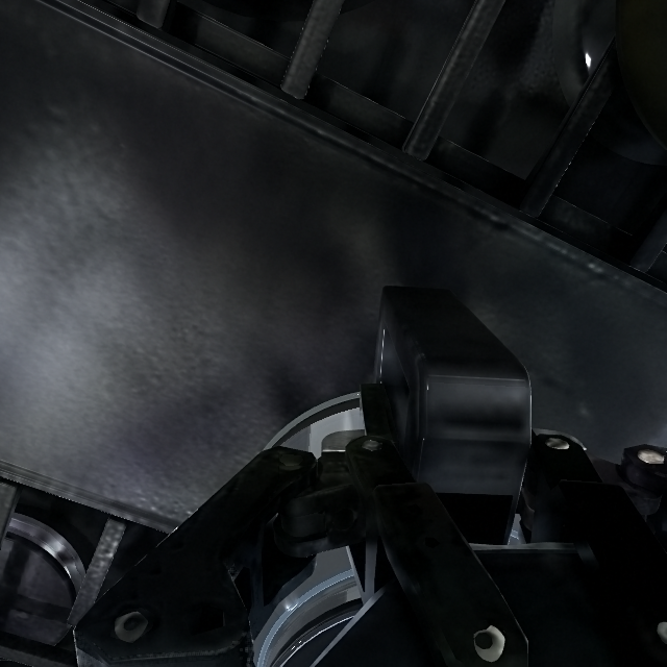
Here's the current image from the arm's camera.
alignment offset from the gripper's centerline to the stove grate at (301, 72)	left 3.8 centimetres, up 11.0 centimetres
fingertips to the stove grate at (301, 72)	14.5 centimetres
